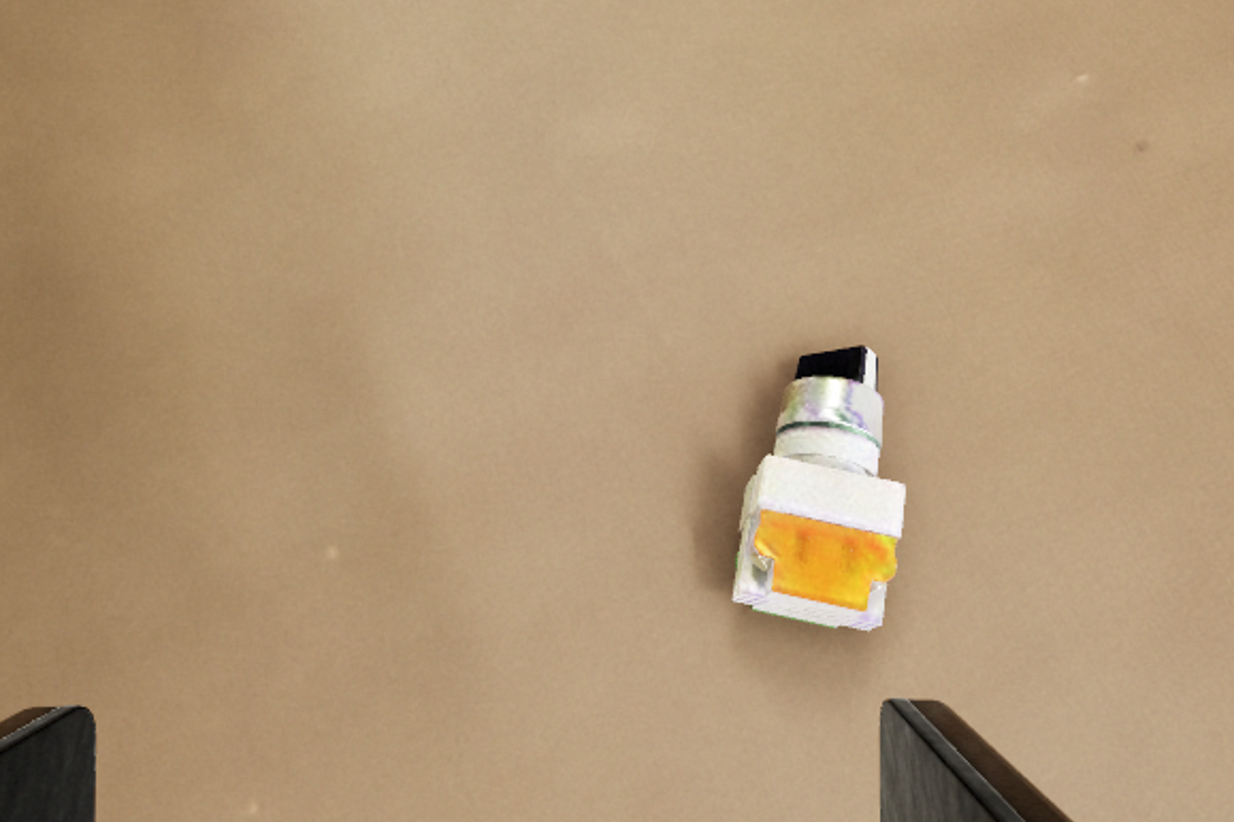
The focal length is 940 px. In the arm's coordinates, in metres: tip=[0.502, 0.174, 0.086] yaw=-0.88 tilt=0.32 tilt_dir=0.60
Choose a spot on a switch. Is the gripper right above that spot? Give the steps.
Switch: at (823, 467)
Spot straight below the gripper: (541, 746)
Offset right in the image ≈ 0.072 m
Offset up in the image ≈ 0.068 m
Image right, in the arm's axes = (cos(yaw), sin(yaw)) = (cos(-0.88), sin(-0.88)) = (0.637, -0.771)
Image up, in the arm's axes = (-sin(yaw), cos(yaw)) = (0.771, 0.637)
Move = offset right × image right + offset up × image up = 0.072 × (0.637, -0.771) + 0.068 × (0.771, 0.637) = (0.098, -0.012) m
Goal = tip + move = (0.502, 0.174) + (0.098, -0.012) = (0.600, 0.162) m
Distance to move = √(0.098² + (-0.012)²) = 0.099 m
Lined up (within 0.02 m)? 0.099 ≥ 0.02, so no
